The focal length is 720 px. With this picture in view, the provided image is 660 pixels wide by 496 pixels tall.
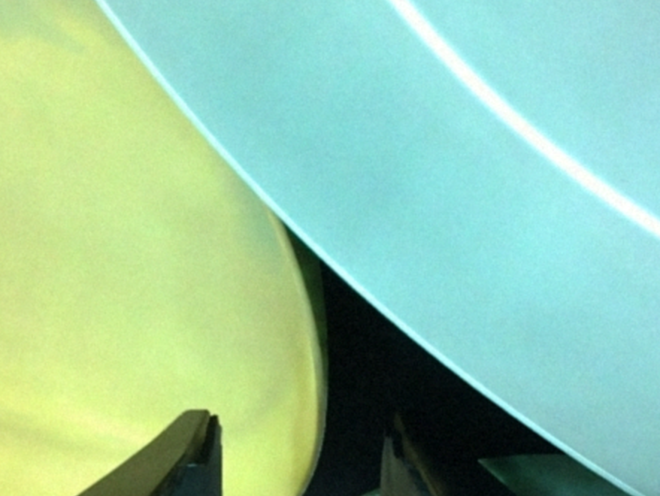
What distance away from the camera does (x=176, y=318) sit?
0.420ft

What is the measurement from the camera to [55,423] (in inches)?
6.94

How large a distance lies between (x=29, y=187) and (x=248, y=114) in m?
0.070

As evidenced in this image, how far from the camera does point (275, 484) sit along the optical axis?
0.123 metres

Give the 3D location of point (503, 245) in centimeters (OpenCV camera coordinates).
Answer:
(1.6, 0.0, 6.7)

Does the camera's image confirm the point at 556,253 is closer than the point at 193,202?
Yes

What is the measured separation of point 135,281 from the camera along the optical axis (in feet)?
0.411

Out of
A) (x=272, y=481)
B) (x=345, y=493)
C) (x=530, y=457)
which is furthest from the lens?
(x=345, y=493)

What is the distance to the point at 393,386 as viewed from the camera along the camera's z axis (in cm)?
11.7

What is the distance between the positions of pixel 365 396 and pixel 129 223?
0.049 metres

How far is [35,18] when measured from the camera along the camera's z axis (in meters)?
0.094

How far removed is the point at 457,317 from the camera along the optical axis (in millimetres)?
65

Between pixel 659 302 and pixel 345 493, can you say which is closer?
pixel 659 302

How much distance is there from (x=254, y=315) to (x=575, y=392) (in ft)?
0.214

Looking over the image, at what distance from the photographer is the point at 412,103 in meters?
0.067

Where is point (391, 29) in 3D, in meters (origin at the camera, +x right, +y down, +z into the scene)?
(0.006, -0.020, 0.067)

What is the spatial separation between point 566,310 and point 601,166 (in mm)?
13

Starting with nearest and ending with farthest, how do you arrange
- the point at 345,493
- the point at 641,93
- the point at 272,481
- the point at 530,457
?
the point at 641,93 → the point at 530,457 → the point at 272,481 → the point at 345,493

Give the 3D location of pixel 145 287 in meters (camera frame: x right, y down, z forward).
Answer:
(-0.032, 0.007, 0.125)

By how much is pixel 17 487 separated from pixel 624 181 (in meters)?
0.168

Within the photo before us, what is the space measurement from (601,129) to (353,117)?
22mm

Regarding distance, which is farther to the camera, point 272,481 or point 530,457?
point 272,481

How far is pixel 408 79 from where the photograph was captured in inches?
2.65
